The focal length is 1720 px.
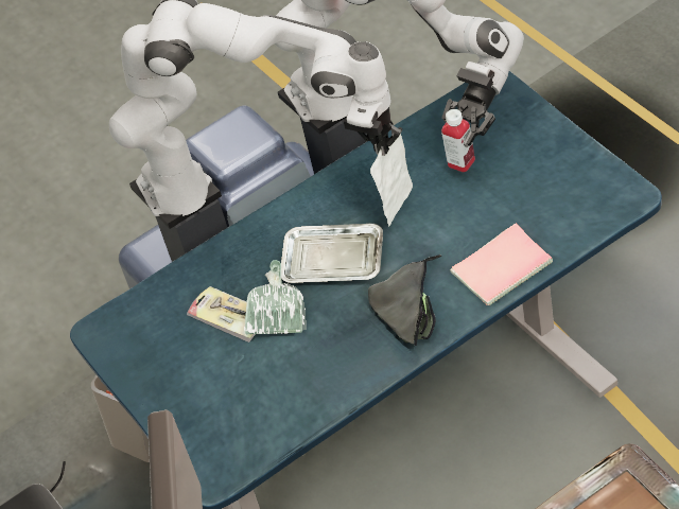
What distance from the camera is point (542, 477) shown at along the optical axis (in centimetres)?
478.7

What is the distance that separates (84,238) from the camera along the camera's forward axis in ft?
18.59

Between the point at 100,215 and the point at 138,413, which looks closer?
the point at 138,413

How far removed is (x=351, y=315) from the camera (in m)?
4.30

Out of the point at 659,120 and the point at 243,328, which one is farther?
the point at 659,120

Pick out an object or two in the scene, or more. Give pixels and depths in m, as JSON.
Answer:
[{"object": "steel tray", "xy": [327, 263], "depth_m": 4.419}, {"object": "gray cloth pouch", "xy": [402, 310], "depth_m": 4.249}, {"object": "white paper sheet", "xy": [392, 171], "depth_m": 4.382}, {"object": "green dustpan", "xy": [265, 312], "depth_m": 4.305}, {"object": "red bottle", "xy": [453, 151], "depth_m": 4.449}, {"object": "spiral notebook", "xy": [498, 276], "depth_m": 4.288}]

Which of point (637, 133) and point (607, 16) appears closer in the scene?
point (637, 133)

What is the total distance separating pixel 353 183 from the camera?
4590mm

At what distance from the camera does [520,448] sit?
4.86 m

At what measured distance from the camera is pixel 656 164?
17.962 feet

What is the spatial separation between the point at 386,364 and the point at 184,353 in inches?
20.46

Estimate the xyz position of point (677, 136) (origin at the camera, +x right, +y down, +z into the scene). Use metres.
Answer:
(1.090, -0.382, 5.540)

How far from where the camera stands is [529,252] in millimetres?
4318

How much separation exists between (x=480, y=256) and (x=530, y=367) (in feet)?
2.64

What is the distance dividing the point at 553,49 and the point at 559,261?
1.75m

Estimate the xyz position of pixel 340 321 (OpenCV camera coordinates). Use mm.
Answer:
(1, 168, 4291)

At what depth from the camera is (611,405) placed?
4.91 m

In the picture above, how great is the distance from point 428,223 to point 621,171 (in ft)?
1.71
